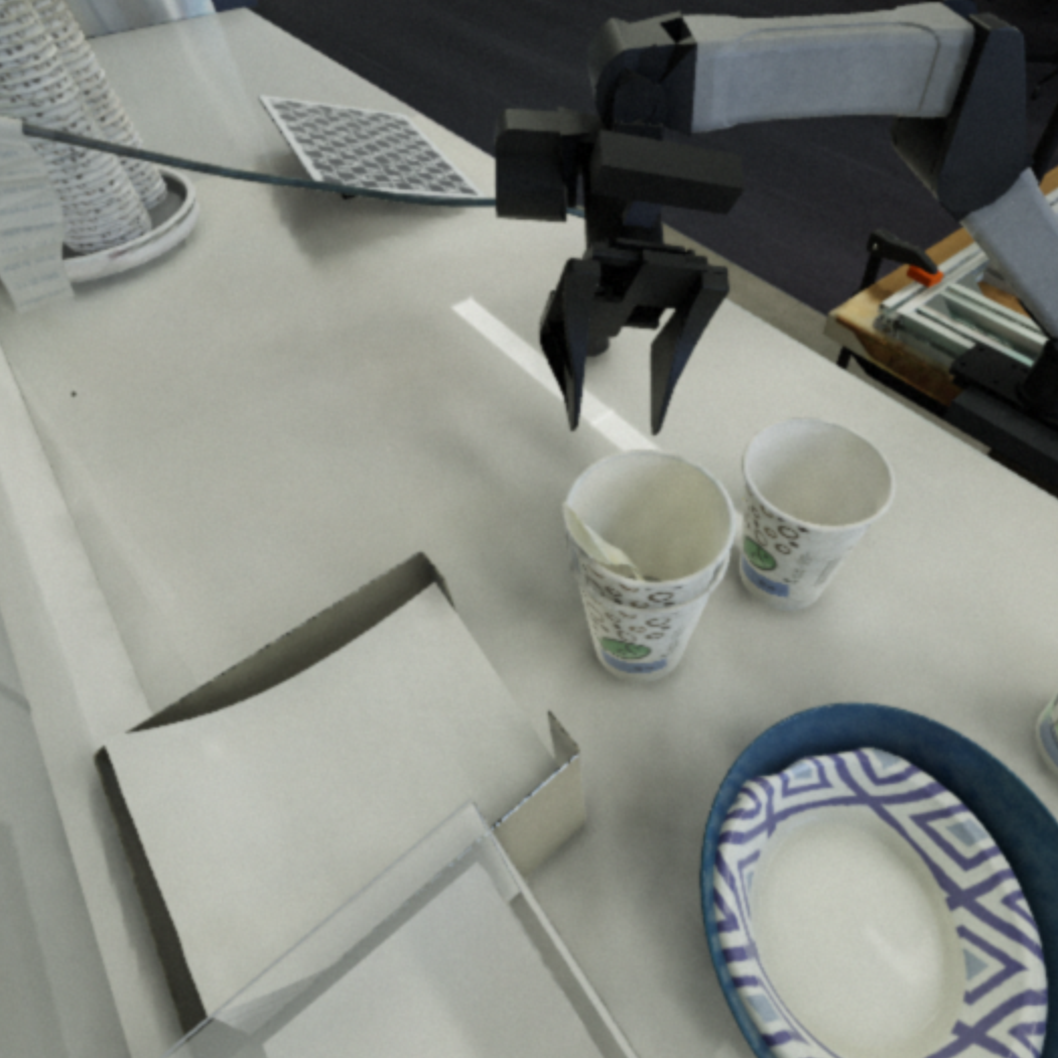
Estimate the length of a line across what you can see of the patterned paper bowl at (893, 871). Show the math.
Actual size ≈ 14.7 cm
Opposite edges: (717, 924), (1035, 924)
Size in the image = 1035 - 717 = 318 px
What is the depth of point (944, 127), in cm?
48.6
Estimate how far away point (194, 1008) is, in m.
0.247
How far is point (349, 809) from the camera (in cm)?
30.2
